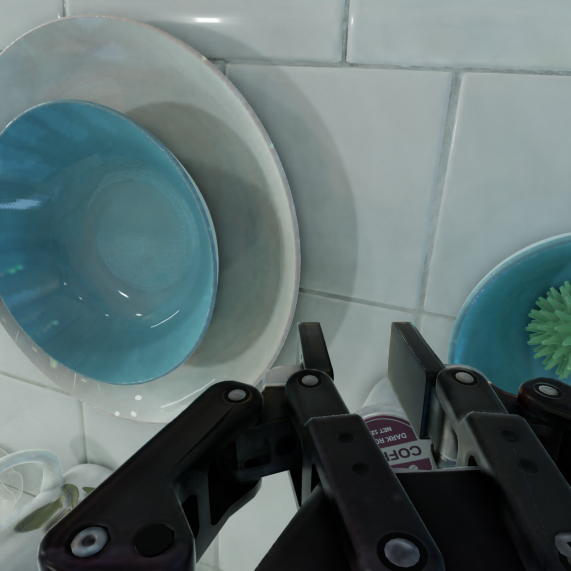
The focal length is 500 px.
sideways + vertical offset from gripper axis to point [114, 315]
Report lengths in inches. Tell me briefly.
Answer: You'd move 4.6 inches left and 1.4 inches down.
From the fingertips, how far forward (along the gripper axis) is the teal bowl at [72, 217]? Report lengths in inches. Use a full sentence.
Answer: Projected onto the approach axis, the distance from the fingertips to the teal bowl at [72, 217] comes to 5.7 inches.
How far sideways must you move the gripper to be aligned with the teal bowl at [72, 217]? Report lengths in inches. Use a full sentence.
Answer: In the left-right direction, the teal bowl at [72, 217] is displaced from the claw by 5.5 inches left.
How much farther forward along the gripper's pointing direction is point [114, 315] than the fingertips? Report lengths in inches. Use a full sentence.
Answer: The gripper's remaining advance to be level with point [114, 315] is 5.1 inches.
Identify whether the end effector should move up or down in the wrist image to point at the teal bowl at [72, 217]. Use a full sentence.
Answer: To point straight at the teal bowl at [72, 217], the robot's hand shifts in its camera picture up.
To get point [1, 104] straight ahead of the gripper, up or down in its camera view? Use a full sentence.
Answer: In the gripper's camera frame, the direction toward point [1, 104] is up.
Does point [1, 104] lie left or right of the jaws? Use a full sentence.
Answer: Compared with the jaws, point [1, 104] is off to the left.
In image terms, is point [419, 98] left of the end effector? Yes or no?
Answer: no
